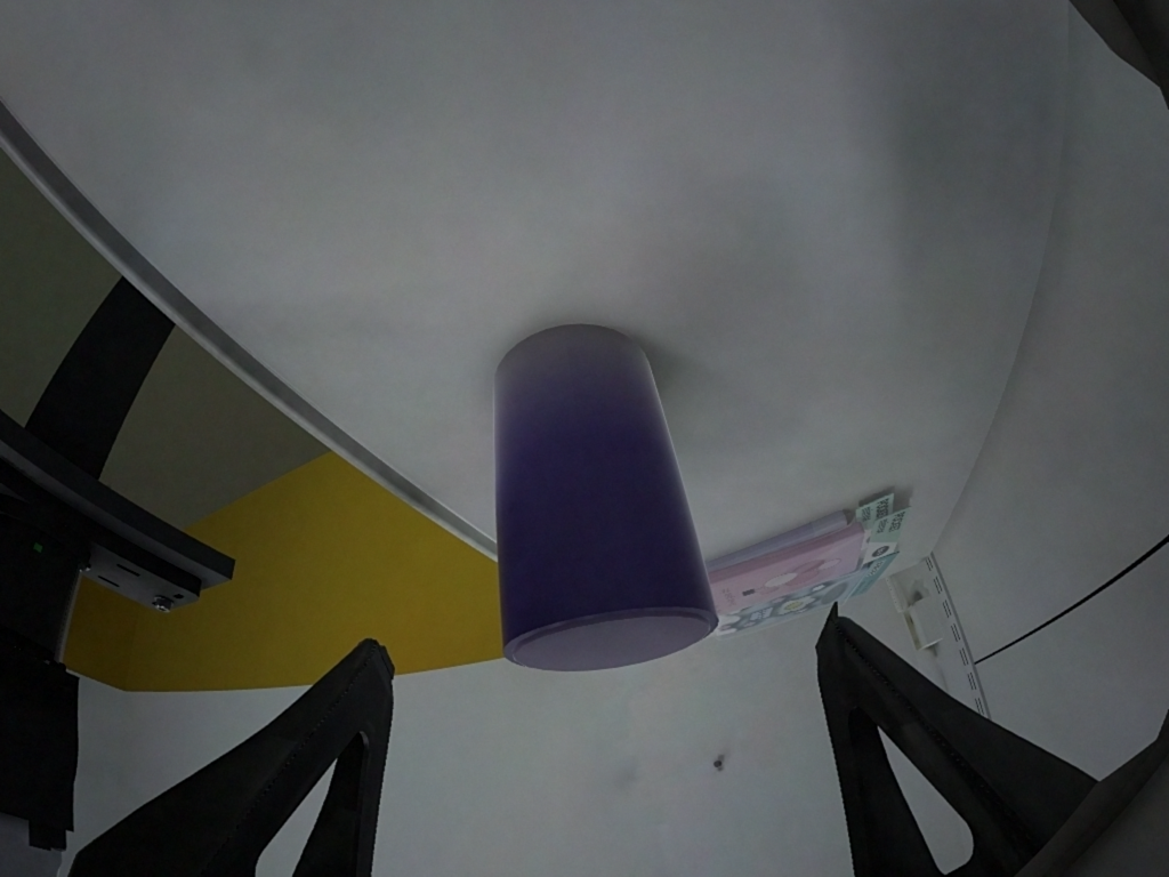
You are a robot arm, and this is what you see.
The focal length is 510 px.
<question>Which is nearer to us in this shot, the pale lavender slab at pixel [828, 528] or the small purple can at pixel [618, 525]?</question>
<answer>The small purple can</answer>
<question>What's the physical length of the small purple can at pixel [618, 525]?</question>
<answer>94 mm</answer>
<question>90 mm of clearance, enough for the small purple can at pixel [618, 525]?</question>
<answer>Yes</answer>
